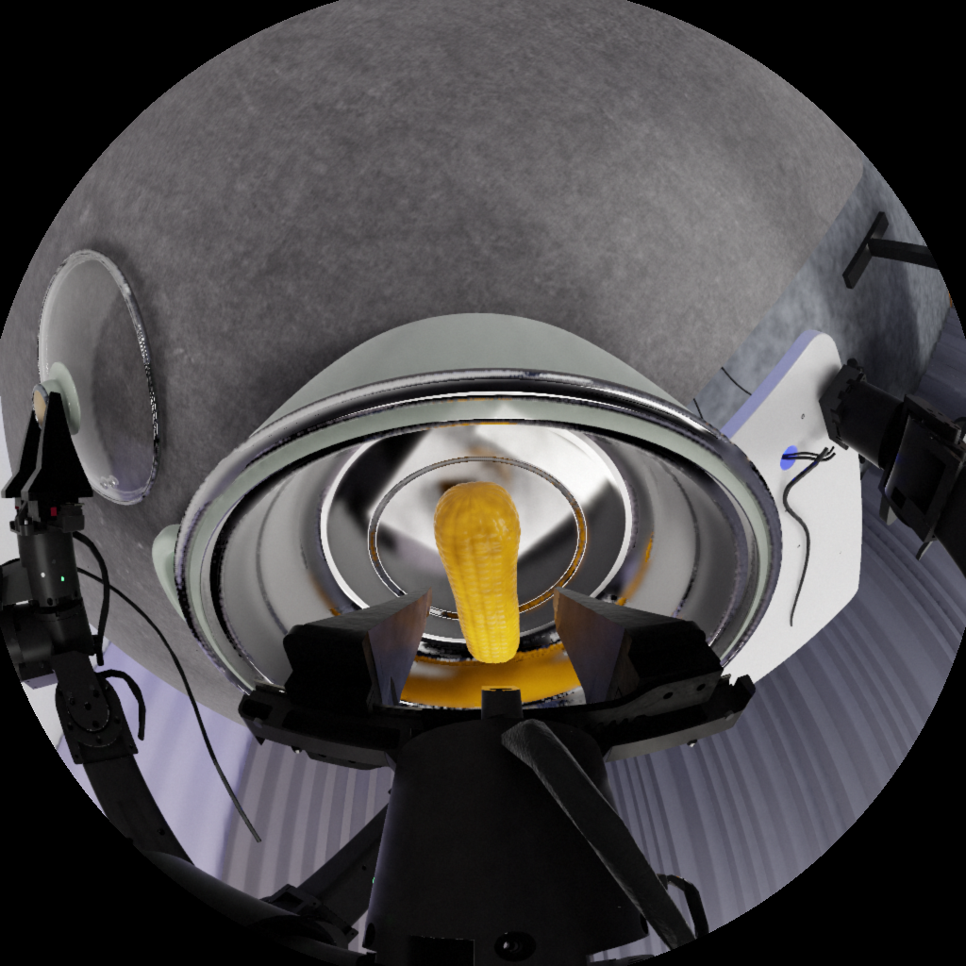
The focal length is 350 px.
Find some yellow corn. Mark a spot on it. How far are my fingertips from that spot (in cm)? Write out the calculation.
Where the fingertips would meet: pixel (492, 592), depth ≈ 16.8 cm
Yellow corn: pixel (492, 516), depth ≈ 13.6 cm
Forward = object depth - fingertip depth = 13.6 - 16.8 = -3.2 cm
Right of the fingertips ≈ -0.1 cm
Down from the fingertips ≈ -4.1 cm
Total distance = √(forward² + right² + down²) = √((-3.2)² + (-0.1)² + (-4.1)²) = 5.2 cm
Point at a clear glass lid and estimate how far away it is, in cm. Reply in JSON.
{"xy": [108, 405], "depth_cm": 14.0}
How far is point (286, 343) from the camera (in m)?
0.170
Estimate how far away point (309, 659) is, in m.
0.090
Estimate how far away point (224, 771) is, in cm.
73.7
